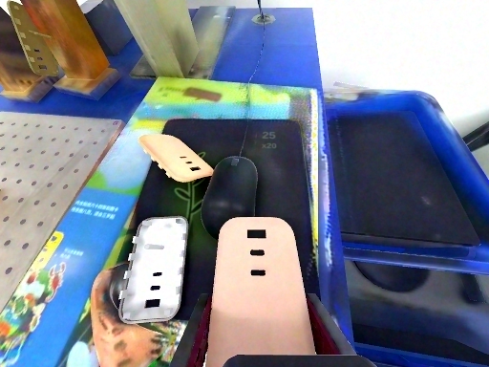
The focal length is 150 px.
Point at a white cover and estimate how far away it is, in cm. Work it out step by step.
Pixel: (159, 250)
Edge pixels: (129, 267), (184, 273)
Apparent size = √((184 - 129)² + (273 - 267)²) = 55 px
Physical size ≈ 5.5 cm
Depth = focal length × physical size / apparent size = 150 × 5.5 / 55 = 15.0 cm
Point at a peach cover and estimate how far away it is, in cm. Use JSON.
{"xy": [260, 323], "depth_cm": 7.5}
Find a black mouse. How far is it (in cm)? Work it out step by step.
Pixel: (233, 195)
Edge pixels: (204, 196), (254, 200)
Apparent size = √((254 - 204)² + (200 - 196)²) = 50 px
Physical size ≈ 5.0 cm
Depth = focal length × physical size / apparent size = 150 × 5.0 / 50 = 15.0 cm
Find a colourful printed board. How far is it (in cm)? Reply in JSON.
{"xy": [80, 254], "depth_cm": 15.8}
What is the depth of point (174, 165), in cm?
15.7
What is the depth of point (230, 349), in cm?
7.1
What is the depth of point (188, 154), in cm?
18.6
